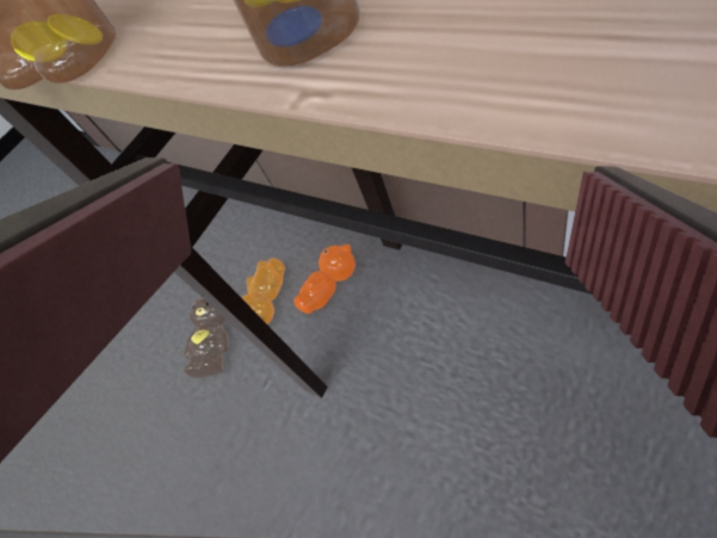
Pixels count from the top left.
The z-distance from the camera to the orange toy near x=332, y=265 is 101.8 cm.
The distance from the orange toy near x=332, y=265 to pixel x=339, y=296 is 7.9 cm.
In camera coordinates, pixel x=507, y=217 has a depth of 89.1 cm.
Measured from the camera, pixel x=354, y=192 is 108.3 cm away.
